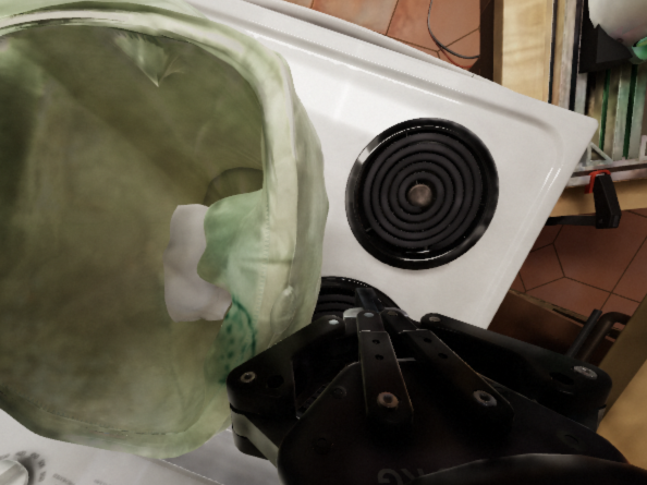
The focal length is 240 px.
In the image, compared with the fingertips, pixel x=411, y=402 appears lower.
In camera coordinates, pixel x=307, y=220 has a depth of 15.7 cm.
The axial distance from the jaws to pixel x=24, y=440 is 4.4 cm.
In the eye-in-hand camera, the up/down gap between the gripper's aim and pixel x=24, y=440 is 18.9 cm down.
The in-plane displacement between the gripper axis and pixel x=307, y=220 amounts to 3.8 cm to the left and 5.3 cm up.
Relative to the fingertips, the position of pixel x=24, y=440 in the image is lower.
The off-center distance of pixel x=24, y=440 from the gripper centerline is 35.2 cm to the left.
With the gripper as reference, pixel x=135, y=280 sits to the left.
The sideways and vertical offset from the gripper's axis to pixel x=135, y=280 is 22.5 cm to the left and 1.8 cm down.
